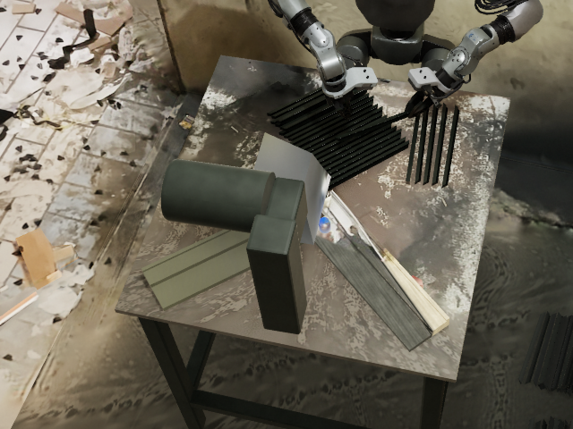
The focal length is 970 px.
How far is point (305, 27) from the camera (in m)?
2.083
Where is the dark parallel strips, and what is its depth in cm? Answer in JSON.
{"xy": [298, 124], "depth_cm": 232.3}
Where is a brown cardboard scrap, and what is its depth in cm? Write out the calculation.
Location: (41, 252)
Edges: (26, 264), (64, 244)
Span in the image = sqrt((64 - 26)**2 + (264 - 244)**2) = 43 px
Physical span ~ 13.5 cm
Distance = focal length * physical span / span in the image = 970 * 13.5 / 43 = 304.5 cm
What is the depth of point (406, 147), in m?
2.272
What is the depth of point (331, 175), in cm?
223.8
